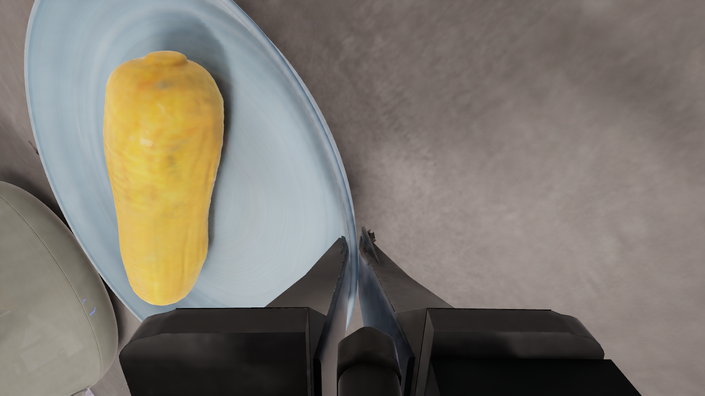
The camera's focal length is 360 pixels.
I'm teleoperating. How do I nudge the gripper in its own frame to get to the yellow vegetable? No need to be exact.
0.08m to the left; 0.02m up; 0.01m forward
